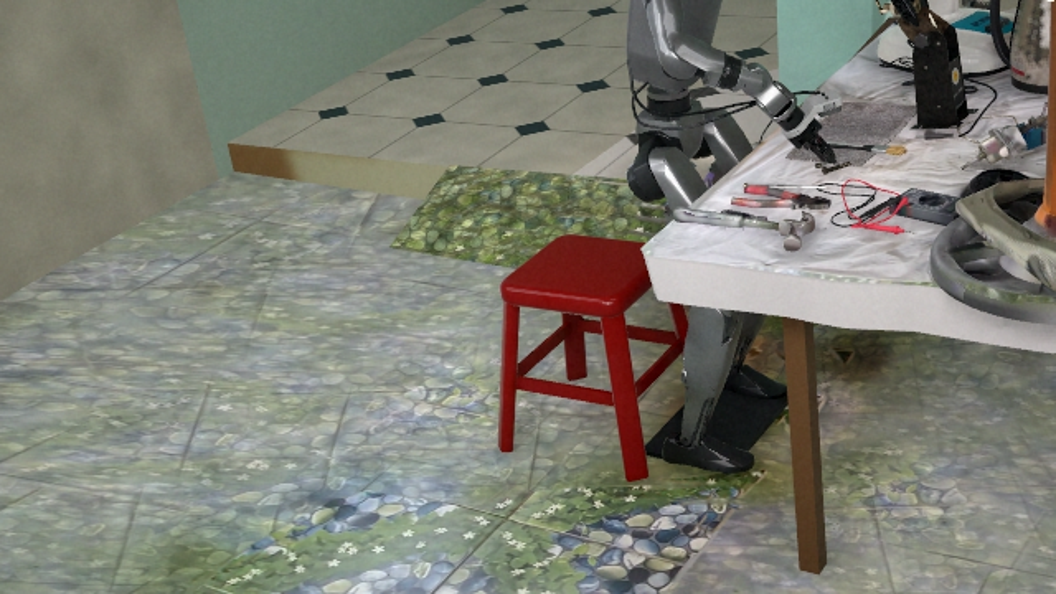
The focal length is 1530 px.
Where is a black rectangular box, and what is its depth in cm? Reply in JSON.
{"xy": [936, 60], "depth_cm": 293.4}
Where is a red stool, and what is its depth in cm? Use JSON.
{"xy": [575, 291], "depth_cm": 317.1}
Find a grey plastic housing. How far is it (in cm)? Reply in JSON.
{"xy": [1018, 246], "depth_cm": 234.4}
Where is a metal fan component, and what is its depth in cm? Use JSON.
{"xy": [1005, 147], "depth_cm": 277.0}
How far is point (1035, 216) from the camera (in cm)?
239.2
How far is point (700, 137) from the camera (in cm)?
313.4
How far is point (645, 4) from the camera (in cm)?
280.9
